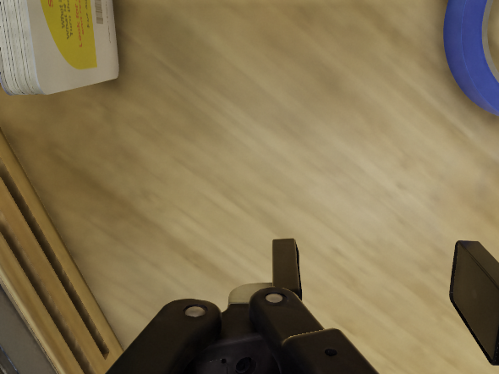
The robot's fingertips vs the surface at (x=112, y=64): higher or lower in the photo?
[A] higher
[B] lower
B
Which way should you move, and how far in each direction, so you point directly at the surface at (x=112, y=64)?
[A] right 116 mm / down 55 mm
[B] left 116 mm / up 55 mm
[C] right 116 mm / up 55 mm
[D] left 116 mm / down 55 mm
B
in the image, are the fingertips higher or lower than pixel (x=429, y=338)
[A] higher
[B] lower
A
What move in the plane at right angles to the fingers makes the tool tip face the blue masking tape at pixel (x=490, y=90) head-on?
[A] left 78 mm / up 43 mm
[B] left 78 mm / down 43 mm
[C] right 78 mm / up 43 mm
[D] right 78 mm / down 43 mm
C
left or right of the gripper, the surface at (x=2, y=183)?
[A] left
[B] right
A
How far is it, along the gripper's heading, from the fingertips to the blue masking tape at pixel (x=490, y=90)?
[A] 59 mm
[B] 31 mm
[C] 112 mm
C
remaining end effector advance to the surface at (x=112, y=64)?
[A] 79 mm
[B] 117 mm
B
